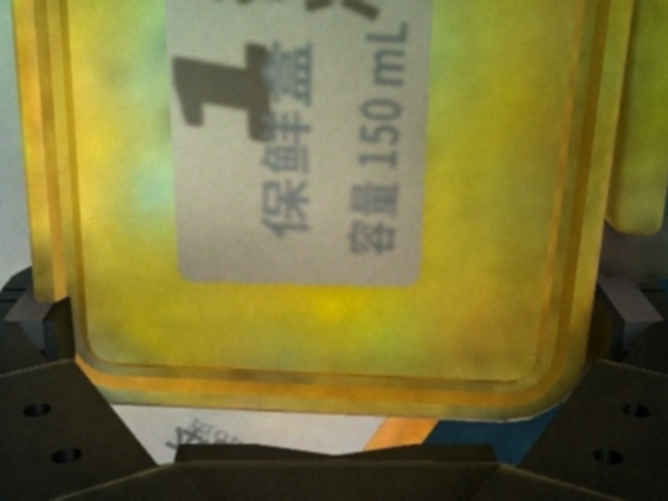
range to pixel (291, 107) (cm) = 11.8
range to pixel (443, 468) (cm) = 9.0
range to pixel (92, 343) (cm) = 12.9
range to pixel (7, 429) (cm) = 8.4
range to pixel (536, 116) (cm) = 11.9
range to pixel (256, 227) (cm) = 12.3
